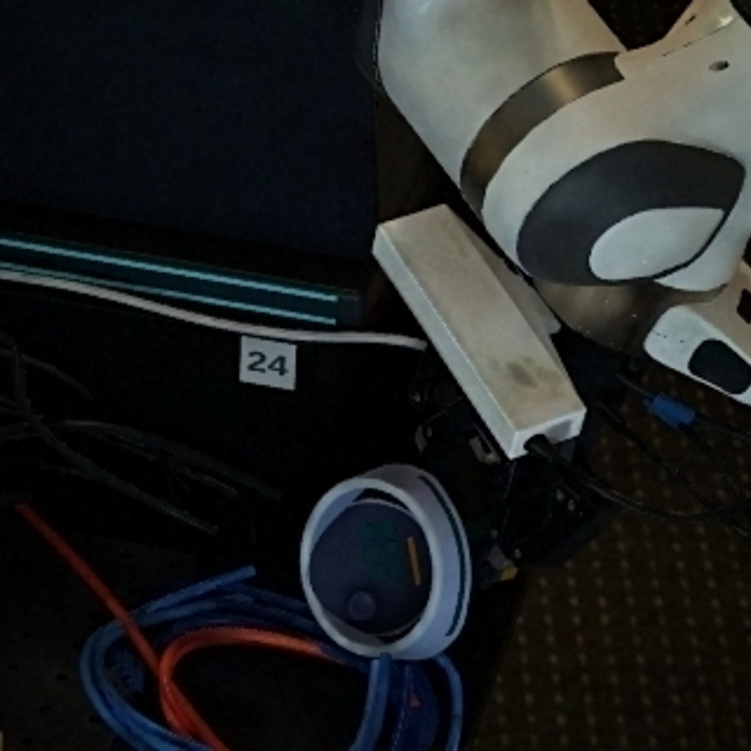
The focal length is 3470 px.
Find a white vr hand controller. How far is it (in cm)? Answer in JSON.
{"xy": [367, 590], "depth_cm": 171.1}
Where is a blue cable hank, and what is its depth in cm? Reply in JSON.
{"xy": [245, 573], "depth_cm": 174.3}
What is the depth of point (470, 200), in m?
1.515
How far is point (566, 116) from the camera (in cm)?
147.5
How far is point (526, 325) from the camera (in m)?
1.581
